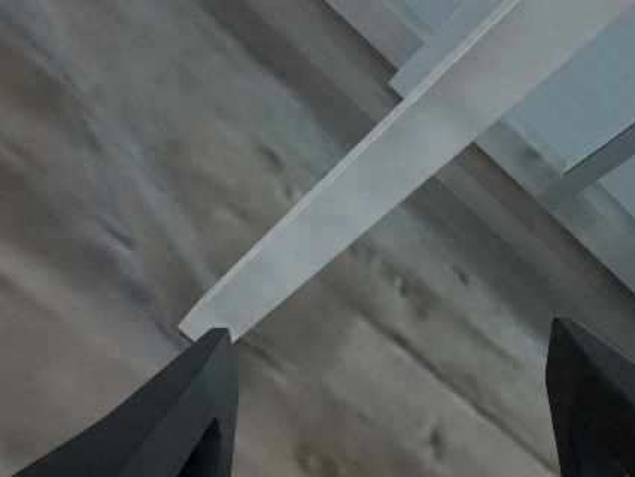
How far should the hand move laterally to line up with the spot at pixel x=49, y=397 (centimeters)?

23 centimeters to the left

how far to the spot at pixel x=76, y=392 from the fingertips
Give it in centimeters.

45 centimeters

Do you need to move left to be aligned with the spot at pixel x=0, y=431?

yep

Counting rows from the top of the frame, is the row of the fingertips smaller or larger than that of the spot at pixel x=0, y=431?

smaller

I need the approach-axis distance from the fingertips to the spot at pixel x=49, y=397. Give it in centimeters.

26 centimeters

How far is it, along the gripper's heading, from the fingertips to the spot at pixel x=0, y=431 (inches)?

9 inches

